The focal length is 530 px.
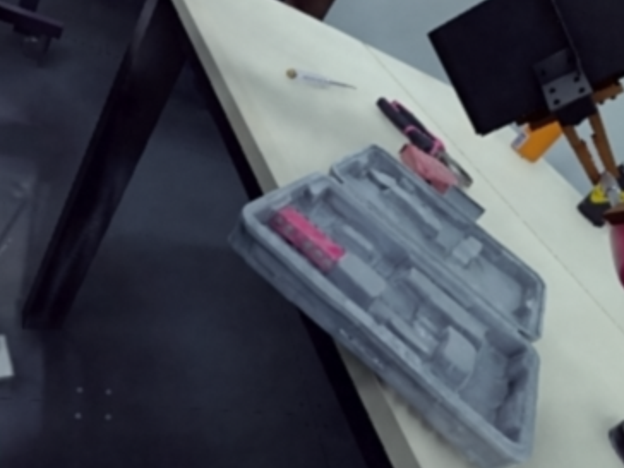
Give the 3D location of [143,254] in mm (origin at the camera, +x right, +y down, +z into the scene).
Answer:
(-428, 51, 1343)

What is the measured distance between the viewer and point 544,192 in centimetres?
83.3

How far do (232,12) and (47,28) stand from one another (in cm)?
131.9

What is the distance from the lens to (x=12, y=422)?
2.937 feet

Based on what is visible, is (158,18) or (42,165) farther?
(42,165)

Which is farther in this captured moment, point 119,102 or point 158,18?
point 119,102

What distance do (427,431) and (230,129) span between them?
1.149 feet

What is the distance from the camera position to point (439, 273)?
1.187ft

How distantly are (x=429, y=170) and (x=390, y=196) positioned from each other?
0.11 metres

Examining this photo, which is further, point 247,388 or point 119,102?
point 247,388

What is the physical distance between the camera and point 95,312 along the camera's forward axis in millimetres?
1140

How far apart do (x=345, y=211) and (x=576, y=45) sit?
7.69 inches

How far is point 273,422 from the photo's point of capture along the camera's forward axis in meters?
1.18

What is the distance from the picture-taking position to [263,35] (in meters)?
0.64

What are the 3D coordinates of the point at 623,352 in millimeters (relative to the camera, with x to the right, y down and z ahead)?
(300, 113, 505)

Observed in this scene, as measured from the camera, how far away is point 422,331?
32.0cm

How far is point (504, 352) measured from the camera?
35.8 centimetres
